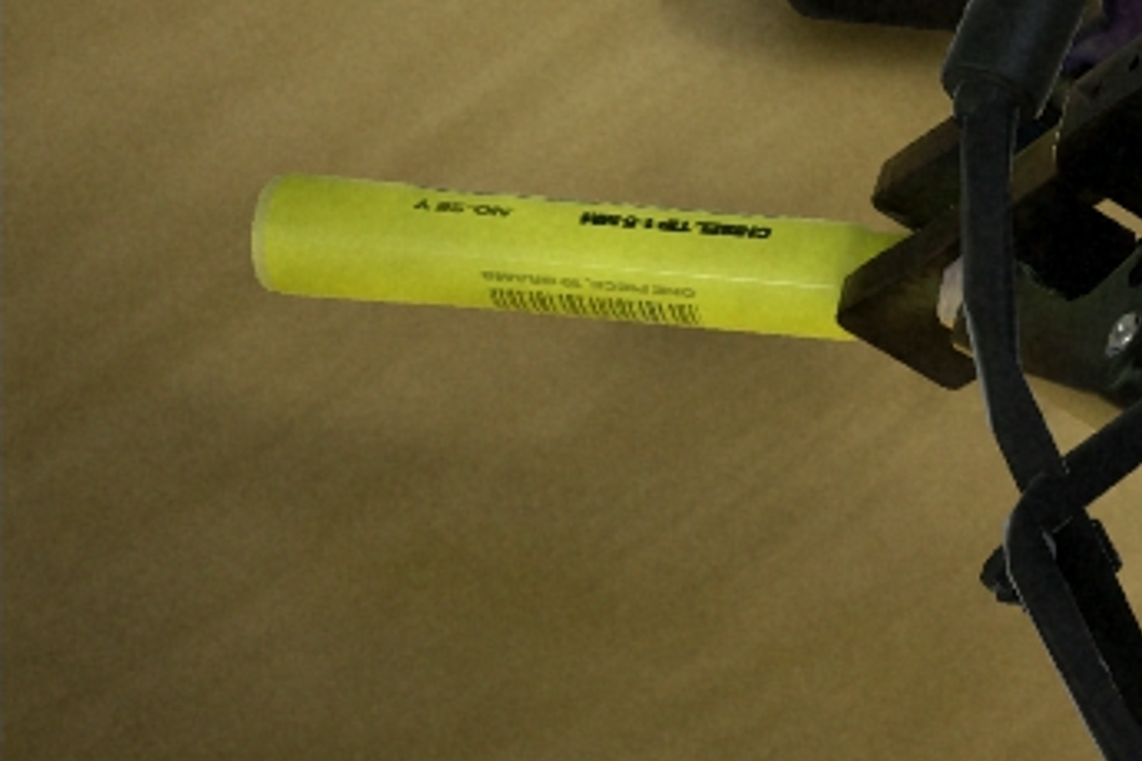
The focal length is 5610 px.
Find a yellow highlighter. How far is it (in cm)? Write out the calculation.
Pixel: (445, 236)
Opposite edges: (555, 313), (565, 199)
Span in the image = √((565 - 555)² + (313 - 199)²) = 114 px
Actual span ≈ 1.7 cm
Depth = focal length × actual span / span in the image = 5610 × 1.7 / 114 = 83.7 cm
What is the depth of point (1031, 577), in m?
0.559
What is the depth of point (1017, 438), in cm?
57.3
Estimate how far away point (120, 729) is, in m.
0.832
